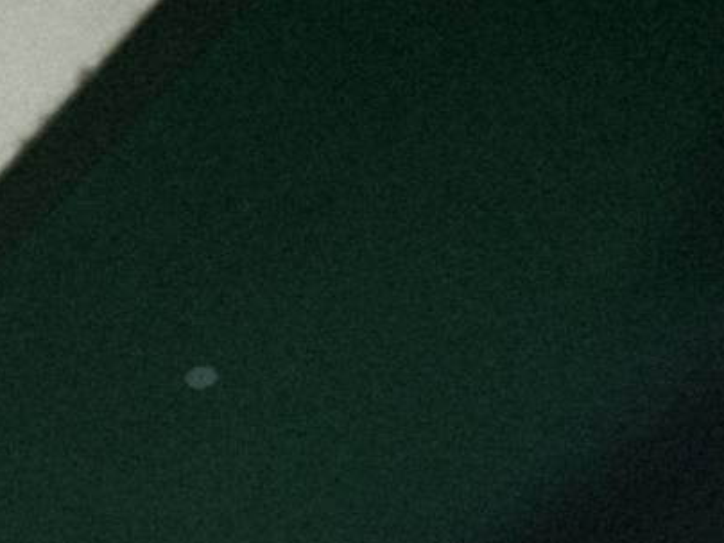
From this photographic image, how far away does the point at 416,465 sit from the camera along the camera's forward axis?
0.27m

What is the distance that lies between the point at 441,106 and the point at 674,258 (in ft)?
0.21

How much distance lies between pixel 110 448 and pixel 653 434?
11.7 cm

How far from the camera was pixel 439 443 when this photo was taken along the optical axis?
26.2 centimetres

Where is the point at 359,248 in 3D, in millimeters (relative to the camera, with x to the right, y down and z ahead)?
(0, -4, 219)

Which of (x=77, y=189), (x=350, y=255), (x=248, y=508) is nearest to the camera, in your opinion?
(x=77, y=189)

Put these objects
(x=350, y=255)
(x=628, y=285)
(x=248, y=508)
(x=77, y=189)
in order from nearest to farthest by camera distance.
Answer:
(x=77, y=189), (x=350, y=255), (x=628, y=285), (x=248, y=508)

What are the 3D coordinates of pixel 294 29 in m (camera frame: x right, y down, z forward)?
(-0.010, -0.036, 0.186)

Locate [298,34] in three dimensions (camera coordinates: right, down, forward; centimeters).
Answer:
(-0.9, -3.5, 18.7)

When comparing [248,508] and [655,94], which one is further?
[248,508]

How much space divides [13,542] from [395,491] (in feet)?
0.26

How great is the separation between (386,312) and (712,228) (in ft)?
0.21

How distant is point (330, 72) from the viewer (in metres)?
0.19

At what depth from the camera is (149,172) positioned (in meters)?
0.20

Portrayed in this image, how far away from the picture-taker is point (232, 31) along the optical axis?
18.4cm

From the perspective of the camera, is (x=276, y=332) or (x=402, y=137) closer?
(x=402, y=137)

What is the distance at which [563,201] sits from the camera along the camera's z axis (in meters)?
0.22

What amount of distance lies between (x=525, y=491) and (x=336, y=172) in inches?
4.21

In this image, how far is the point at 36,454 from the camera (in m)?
0.24

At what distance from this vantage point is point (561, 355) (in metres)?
0.25

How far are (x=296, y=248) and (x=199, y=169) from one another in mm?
25

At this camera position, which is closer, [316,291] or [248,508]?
[316,291]

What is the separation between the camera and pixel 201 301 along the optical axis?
0.22 meters
